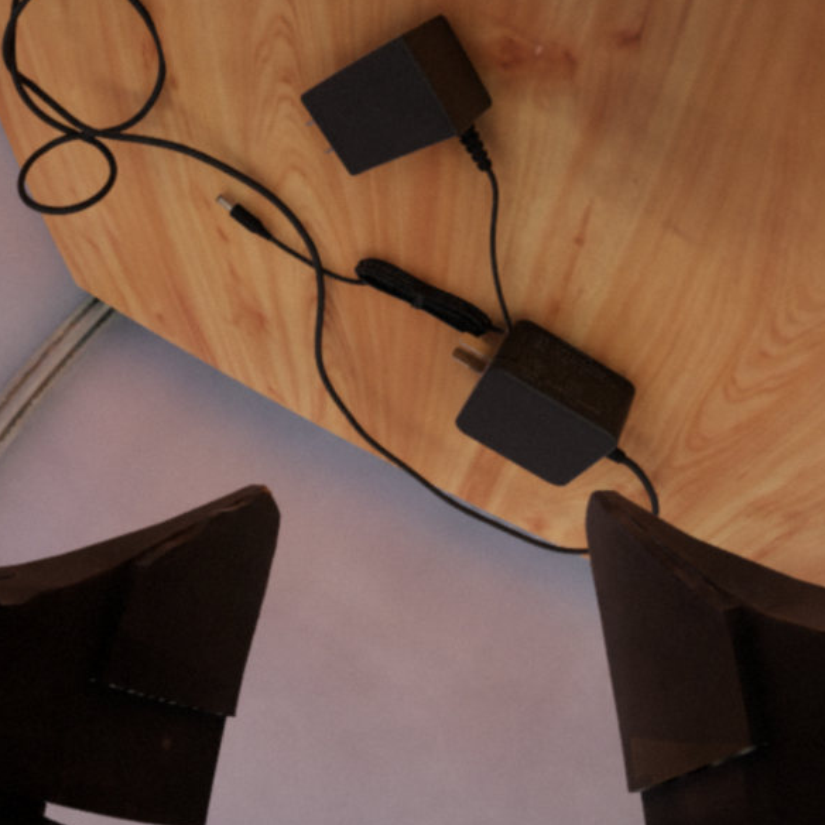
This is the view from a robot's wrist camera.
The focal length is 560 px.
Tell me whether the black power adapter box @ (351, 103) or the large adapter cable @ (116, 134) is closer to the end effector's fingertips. The black power adapter box.
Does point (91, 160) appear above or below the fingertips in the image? Above.
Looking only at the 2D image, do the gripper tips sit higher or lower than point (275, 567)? Higher.
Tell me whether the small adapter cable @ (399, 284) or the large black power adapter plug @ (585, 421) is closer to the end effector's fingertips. The large black power adapter plug.
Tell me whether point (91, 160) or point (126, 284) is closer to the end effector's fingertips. Point (91, 160).
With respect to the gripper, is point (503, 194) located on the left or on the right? Right.
